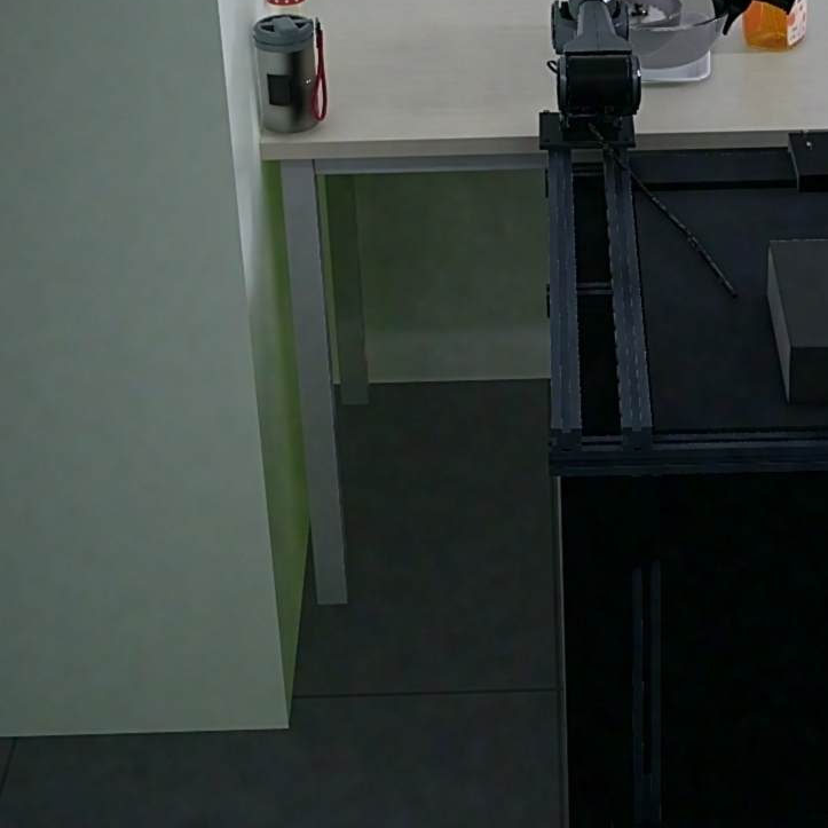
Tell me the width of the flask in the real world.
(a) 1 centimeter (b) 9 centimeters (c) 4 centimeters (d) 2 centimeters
(b)
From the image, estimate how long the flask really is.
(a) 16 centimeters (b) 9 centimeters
(a)
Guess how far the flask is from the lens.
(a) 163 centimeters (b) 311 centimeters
(b)
